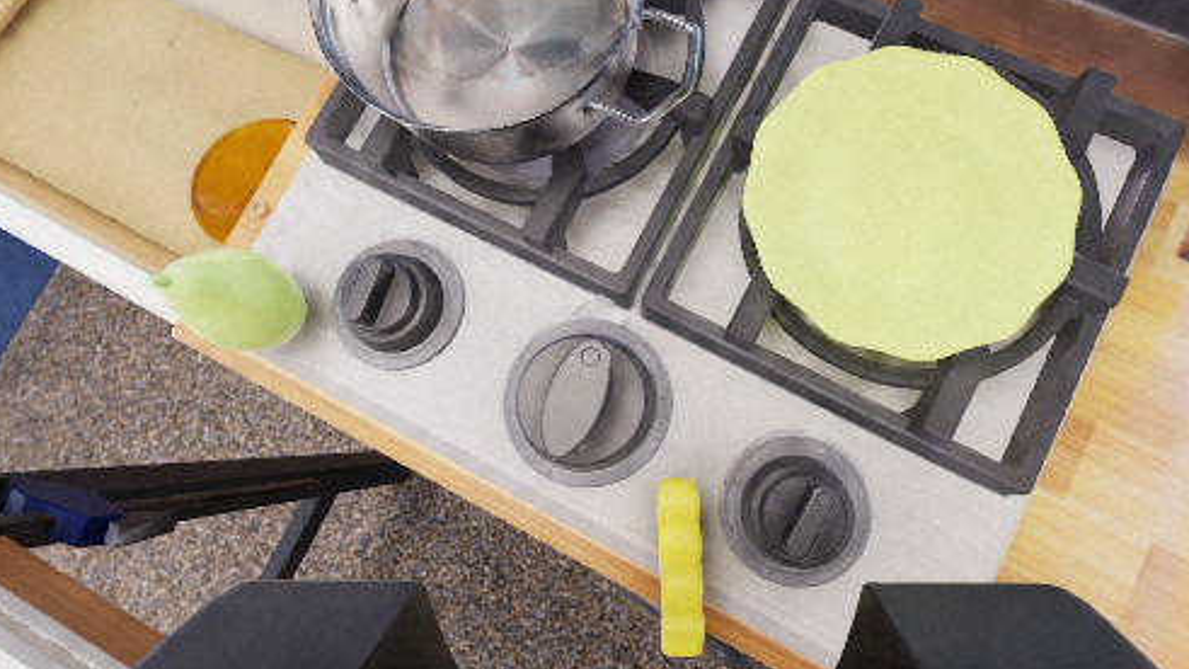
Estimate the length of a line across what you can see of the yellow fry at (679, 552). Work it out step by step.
Real span ≈ 5.4 cm
Opposite edges: (677, 477), (684, 656)
Span in the image = √((684 − 677)² + (656 − 477)²) = 179 px
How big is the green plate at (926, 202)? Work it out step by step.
Real span ≈ 9.5 cm
Opposite edges: (791, 94), (1035, 310)
Span in the image = √((1035 − 791)² + (310 − 94)²) = 326 px
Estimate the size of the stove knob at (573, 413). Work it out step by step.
Real span ≈ 4.5 cm
Opposite edges: (535, 452), (634, 353)
Span in the image = √((634 − 535)² + (452 − 353)²) = 140 px
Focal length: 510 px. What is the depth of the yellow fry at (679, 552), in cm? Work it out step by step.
Depth = focal length × real span ÷ span in the image = 510 × 5.4 ÷ 179 = 15.4 cm
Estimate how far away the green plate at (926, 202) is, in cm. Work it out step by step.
Depth = focal length × real span ÷ span in the image = 510 × 9.5 ÷ 326 = 14.9 cm
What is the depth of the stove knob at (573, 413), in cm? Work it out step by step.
Depth = focal length × real span ÷ span in the image = 510 × 4.5 ÷ 140 = 16.4 cm
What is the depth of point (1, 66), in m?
0.333
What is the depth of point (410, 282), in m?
0.171
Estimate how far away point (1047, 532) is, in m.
0.174
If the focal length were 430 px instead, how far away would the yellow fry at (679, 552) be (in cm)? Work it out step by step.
Depth = focal length × real span ÷ span in the image = 430 × 5.4 ÷ 179 = 13.0 cm
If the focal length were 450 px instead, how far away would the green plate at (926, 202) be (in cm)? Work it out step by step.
Depth = focal length × real span ÷ span in the image = 450 × 9.5 ÷ 326 = 13.1 cm
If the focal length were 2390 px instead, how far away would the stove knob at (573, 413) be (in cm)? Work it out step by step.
Depth = focal length × real span ÷ span in the image = 2390 × 4.5 ÷ 140 = 76.8 cm
